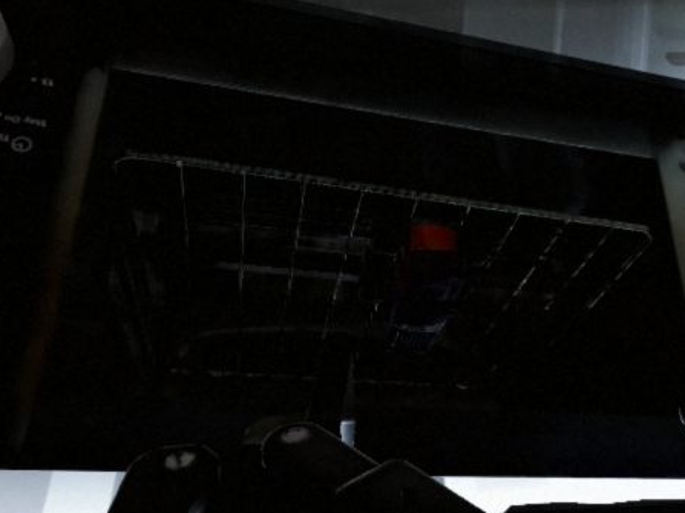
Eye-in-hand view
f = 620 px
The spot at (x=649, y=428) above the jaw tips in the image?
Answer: Nope
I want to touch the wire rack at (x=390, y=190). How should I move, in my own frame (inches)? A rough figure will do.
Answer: Left: 1 inch, up: 1 inch and forward: 4 inches
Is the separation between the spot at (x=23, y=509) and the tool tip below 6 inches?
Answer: Nope
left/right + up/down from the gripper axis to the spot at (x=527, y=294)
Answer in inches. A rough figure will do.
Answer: Right: 2 inches, down: 2 inches
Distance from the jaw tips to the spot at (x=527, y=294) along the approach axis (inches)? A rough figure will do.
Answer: ~8 inches
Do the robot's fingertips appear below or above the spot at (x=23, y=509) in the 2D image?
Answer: Above
